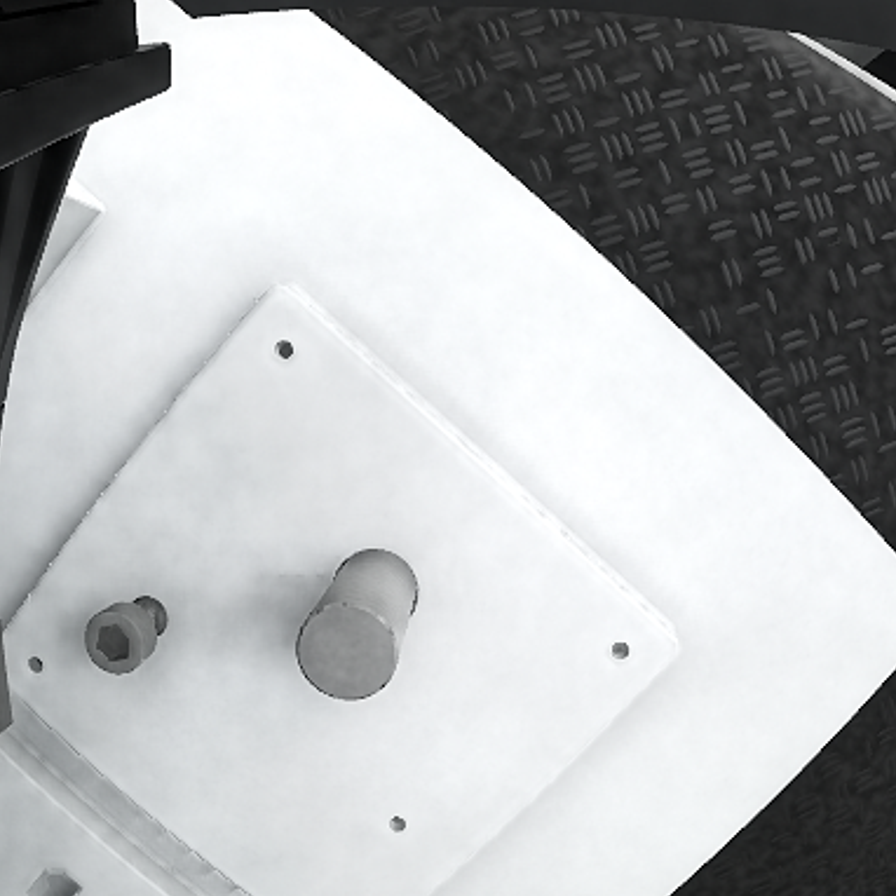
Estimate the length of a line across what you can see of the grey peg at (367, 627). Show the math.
Physical size ≈ 1.5 cm
Endpoints: (314, 609), (403, 639)
Size in the image = √((403 − 314)² + (639 − 609)²) = 94 px
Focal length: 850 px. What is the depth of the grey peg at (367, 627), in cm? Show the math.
Depth = focal length × physical size ÷ size in the image = 850 × 1.5 ÷ 94 = 13.6 cm
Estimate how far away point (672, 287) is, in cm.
17.6
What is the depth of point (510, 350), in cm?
17.1
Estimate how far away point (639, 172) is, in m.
0.17
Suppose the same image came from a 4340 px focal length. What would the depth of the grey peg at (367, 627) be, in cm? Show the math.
Depth = focal length × physical size ÷ size in the image = 4340 × 1.5 ÷ 94 = 69.3 cm
